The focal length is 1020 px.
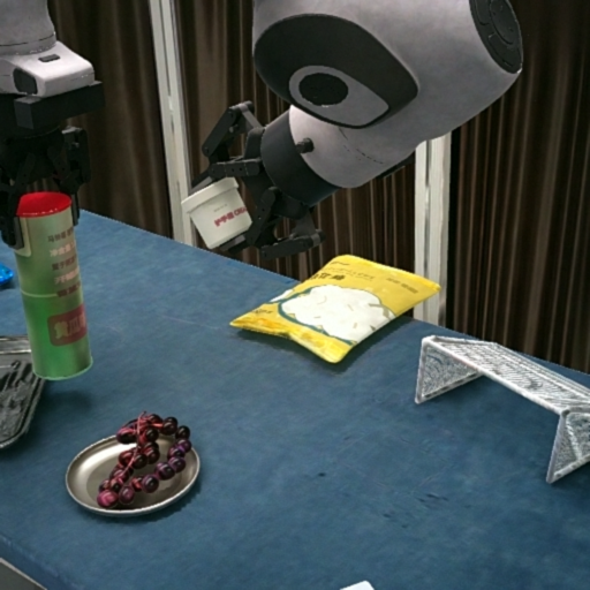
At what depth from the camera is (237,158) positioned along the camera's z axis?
877 mm

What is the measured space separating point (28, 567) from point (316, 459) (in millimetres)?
305

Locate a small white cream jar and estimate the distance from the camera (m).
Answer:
(214, 228), 0.897 m

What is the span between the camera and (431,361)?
113.6cm

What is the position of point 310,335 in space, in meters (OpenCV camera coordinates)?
(0.019, 0.050, 1.243)

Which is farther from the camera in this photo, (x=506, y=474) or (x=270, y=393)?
(x=270, y=393)

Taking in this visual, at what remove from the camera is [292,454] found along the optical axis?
107.5cm

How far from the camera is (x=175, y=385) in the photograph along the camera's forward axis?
1211mm

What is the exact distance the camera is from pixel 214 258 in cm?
153.3

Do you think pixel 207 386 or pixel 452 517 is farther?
pixel 207 386

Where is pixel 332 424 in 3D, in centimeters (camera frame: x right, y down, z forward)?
(4.1, 14.3, 112.2)

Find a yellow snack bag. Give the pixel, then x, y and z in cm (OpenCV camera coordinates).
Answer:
(333, 305), at (4.9, 1.4, 129.2)

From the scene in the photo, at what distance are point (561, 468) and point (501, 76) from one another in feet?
1.60

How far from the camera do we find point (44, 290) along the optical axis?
3.602ft

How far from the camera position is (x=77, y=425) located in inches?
45.03

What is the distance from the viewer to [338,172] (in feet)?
2.51

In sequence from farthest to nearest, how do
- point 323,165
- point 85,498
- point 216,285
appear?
point 216,285 → point 85,498 → point 323,165

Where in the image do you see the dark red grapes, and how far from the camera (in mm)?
[136,430], 1050 mm

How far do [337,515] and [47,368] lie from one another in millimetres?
377

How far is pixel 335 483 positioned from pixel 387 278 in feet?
1.34
